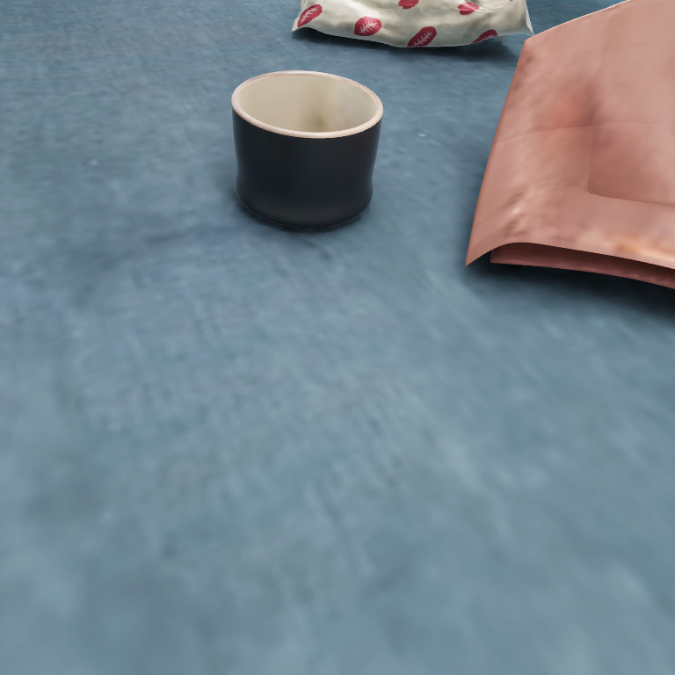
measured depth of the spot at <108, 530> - 12.9 cm
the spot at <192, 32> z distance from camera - 36.2 cm
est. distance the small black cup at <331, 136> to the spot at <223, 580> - 14.1 cm
